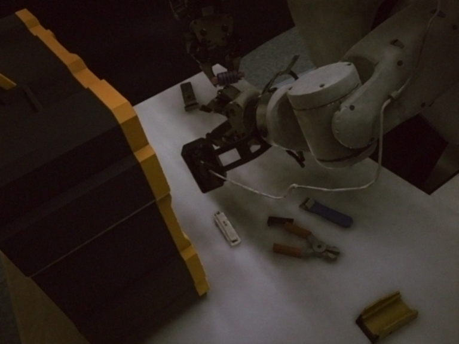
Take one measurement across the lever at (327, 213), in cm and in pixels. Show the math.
Actual size ≈ 8.5 cm
Edges: (303, 201), (351, 225)
Apparent size = √((351 - 303)² + (225 - 201)²) = 54 px
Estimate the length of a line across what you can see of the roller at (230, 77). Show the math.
Actual size ≈ 4.2 cm
Edges: (217, 80), (241, 75)
Apparent size = √((241 - 217)² + (80 - 75)²) = 25 px
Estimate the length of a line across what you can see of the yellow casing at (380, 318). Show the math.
Actual size ≈ 6.3 cm
Edges: (362, 331), (405, 303)
Apparent size = √((405 - 362)² + (331 - 303)²) = 51 px
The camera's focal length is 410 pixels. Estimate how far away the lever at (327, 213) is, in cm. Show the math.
Distance = focal length × actual size / apparent size = 410 × 8.5 / 54 = 64.5 cm
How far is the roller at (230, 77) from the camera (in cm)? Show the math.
Distance = focal length × actual size / apparent size = 410 × 4.2 / 25 = 68.9 cm
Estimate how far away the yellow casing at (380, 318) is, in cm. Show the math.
Distance = focal length × actual size / apparent size = 410 × 6.3 / 51 = 50.6 cm
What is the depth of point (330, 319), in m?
0.50
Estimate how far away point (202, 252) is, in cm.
61.2
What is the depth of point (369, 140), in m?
0.42
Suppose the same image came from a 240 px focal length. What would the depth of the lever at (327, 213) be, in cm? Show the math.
Distance = focal length × actual size / apparent size = 240 × 8.5 / 54 = 37.8 cm
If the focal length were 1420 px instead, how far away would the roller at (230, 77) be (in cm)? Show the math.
Distance = focal length × actual size / apparent size = 1420 × 4.2 / 25 = 238.6 cm
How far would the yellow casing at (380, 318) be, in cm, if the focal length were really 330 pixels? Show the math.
Distance = focal length × actual size / apparent size = 330 × 6.3 / 51 = 40.8 cm
